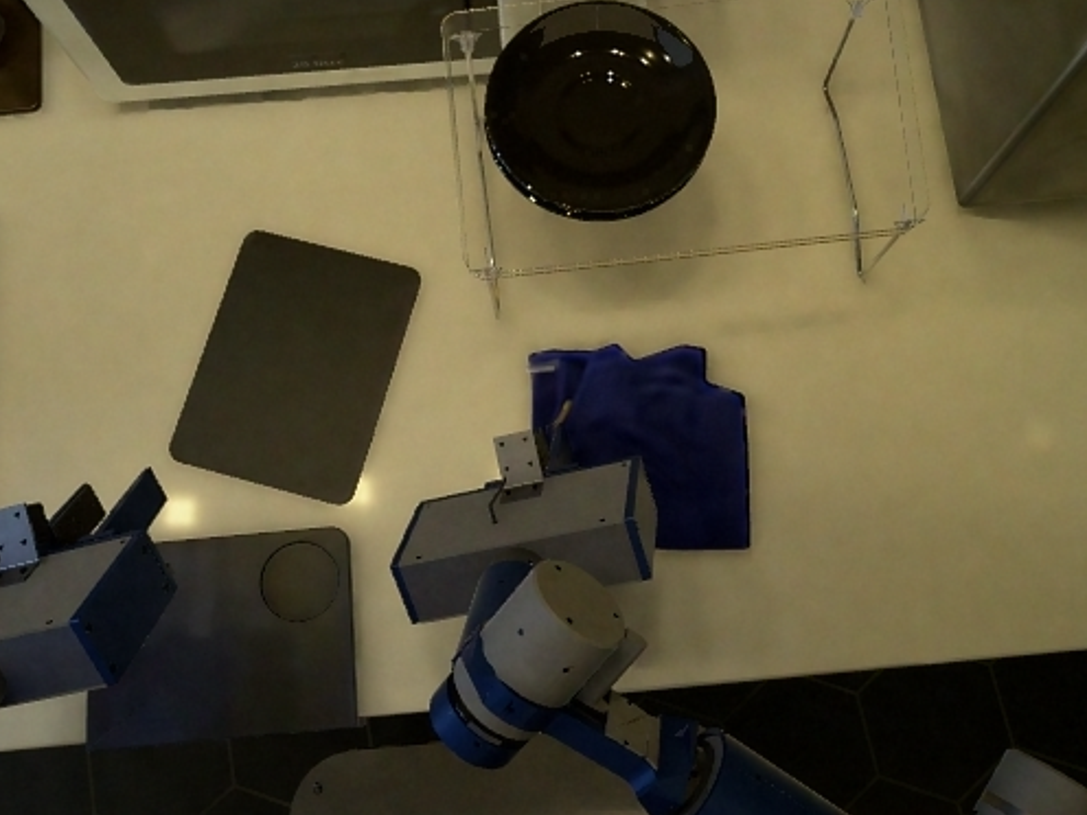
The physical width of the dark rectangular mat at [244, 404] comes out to 149 mm.
